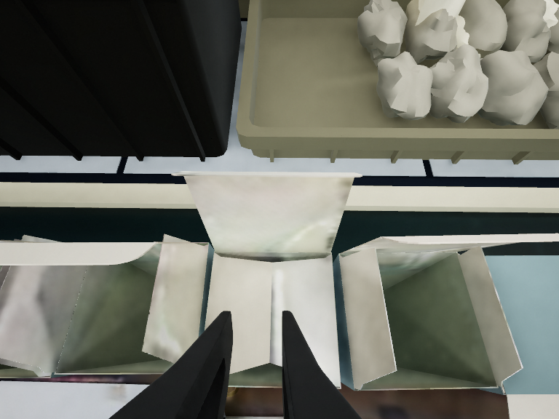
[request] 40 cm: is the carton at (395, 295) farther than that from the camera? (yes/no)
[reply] No
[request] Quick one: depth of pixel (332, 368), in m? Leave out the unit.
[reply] 0.136
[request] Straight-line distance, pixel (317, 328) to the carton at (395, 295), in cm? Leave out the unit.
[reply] 13.4
